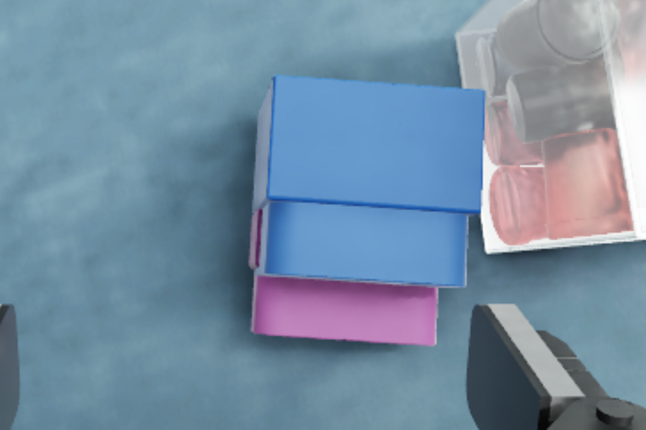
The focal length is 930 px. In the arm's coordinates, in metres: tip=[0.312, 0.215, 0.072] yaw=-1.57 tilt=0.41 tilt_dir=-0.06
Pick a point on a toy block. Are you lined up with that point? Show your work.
Toy block: at (330, 214)
Where the gripper would land: (218, 319)
Offset right in the picture ≈ 0.031 m
Offset up in the picture ≈ 0.031 m
Picture right, in the arm's axes = (cos(yaw), sin(yaw)) = (cos(-1.57), sin(-1.57)) = (0.001, -1.000)
Picture up, in the arm's axes = (-sin(yaw), cos(yaw)) = (1.000, 0.001)
Move = offset right × picture right + offset up × picture up = 0.031 × (0.001, -1.000) + 0.031 × (1.000, 0.001) = (0.031, -0.031) m
Goal = tip + move = (0.312, 0.215) + (0.031, -0.031) = (0.343, 0.184) m
Distance to move = √(0.031² + (-0.031)²) = 0.044 m
Lined up (within 0.02 m)? 0.044 ≥ 0.02, so no
